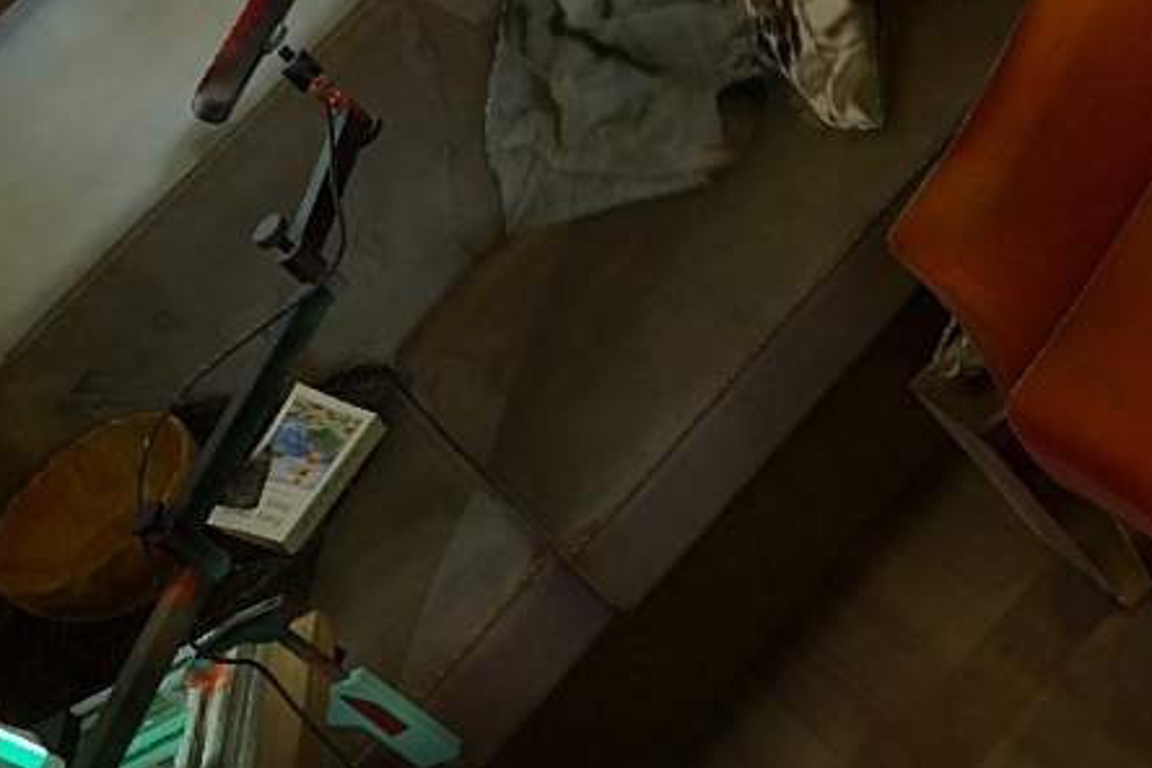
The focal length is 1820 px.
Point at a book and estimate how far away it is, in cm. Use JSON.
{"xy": [315, 434], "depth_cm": 218.0}
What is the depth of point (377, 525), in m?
2.08
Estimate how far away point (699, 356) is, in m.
1.95
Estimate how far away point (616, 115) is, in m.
2.26
